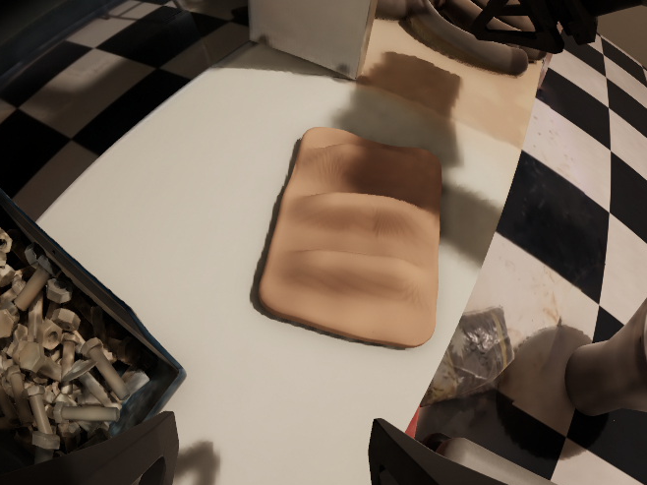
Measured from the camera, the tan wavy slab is 0.25 m away.
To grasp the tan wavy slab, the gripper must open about 0.10 m.
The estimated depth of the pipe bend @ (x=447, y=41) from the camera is 0.34 m.
